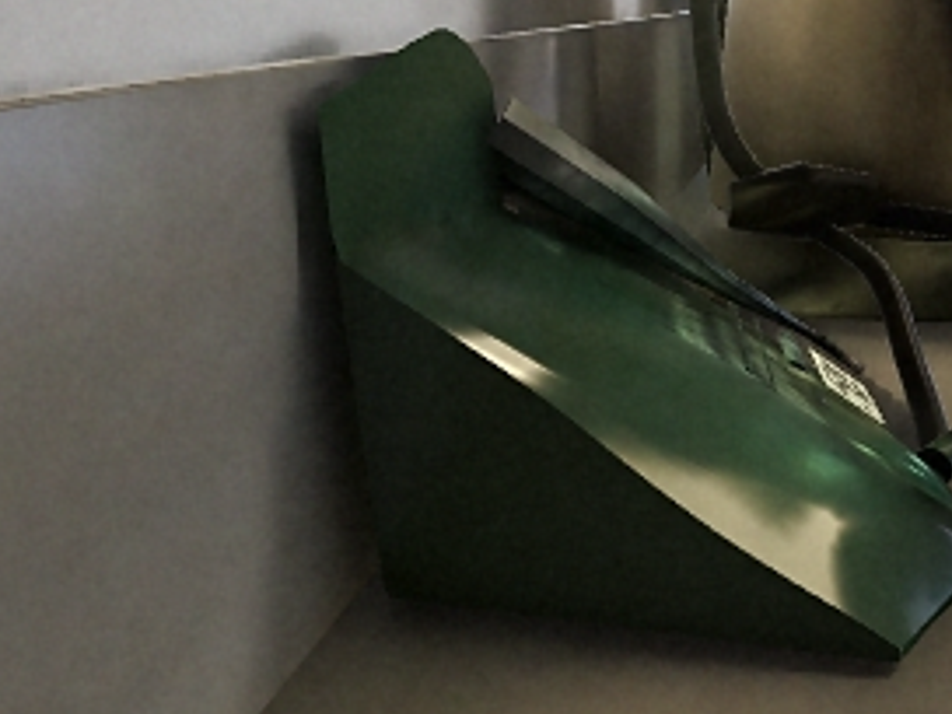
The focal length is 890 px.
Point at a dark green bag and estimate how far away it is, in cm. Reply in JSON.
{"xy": [561, 386], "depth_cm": 14.6}
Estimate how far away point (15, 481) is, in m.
0.097
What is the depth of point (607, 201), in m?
0.207
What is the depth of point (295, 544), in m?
0.151
